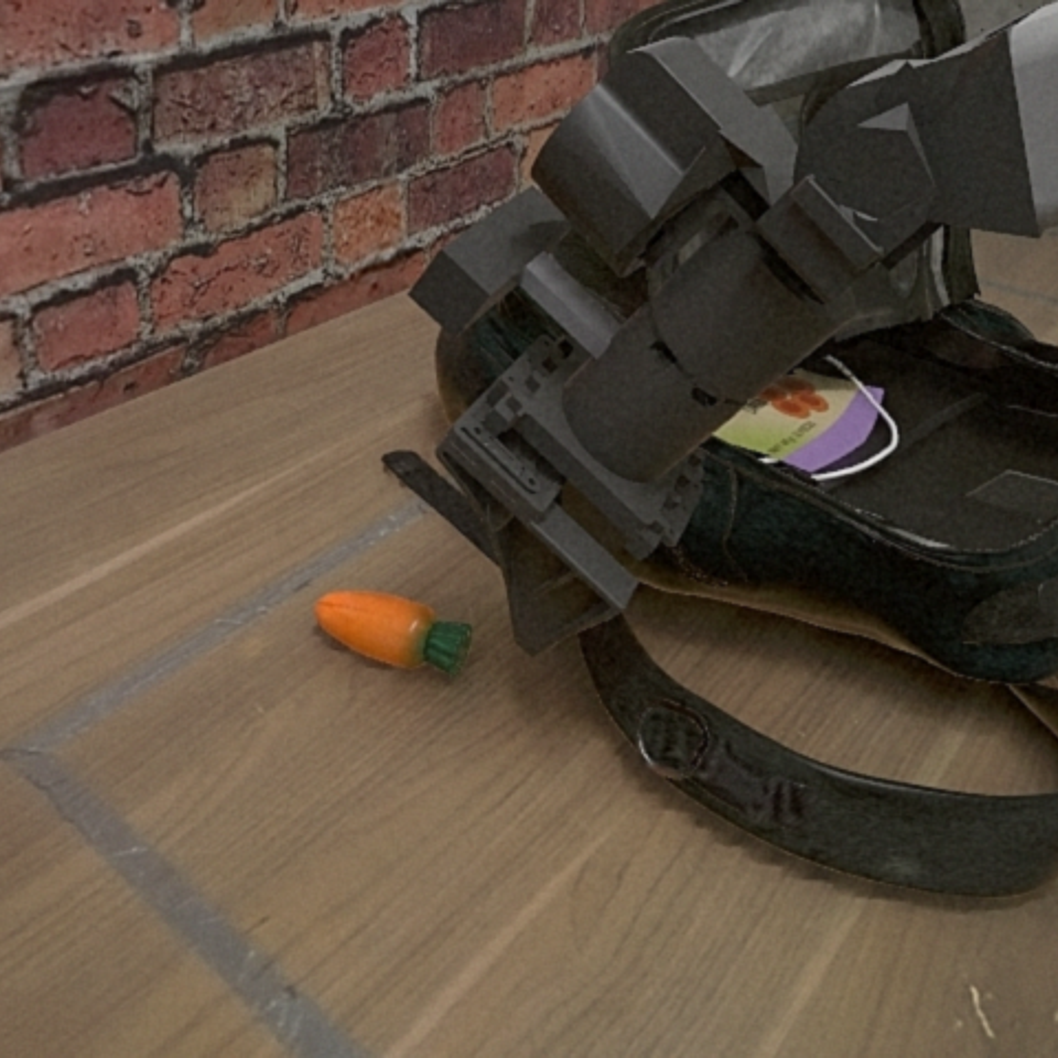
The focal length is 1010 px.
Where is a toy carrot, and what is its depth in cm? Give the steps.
Location: (371, 624)
Opposite edges: (315, 606), (469, 652)
Span in pixels = sqrt((469 - 315)^2 + (652 - 606)^2) = 161 px
Physical span: about 9.1 cm
Distance from the camera = focal length * physical span / span in pixels = 1010 * 9.1 / 161 = 57.1 cm
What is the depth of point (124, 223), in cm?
73.4
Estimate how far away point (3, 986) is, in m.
0.406
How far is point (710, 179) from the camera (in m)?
0.342
